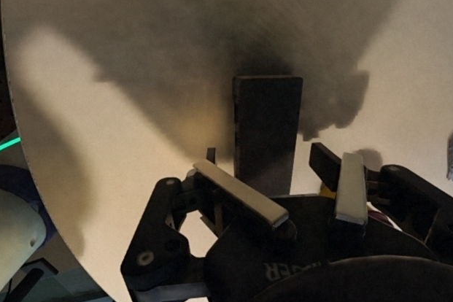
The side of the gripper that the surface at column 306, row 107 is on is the right.
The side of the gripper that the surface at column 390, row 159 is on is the right.
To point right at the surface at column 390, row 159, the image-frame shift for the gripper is down.
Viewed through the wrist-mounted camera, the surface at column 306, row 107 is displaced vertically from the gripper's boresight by 3.3 cm up.
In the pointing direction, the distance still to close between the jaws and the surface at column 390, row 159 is 1.9 cm.
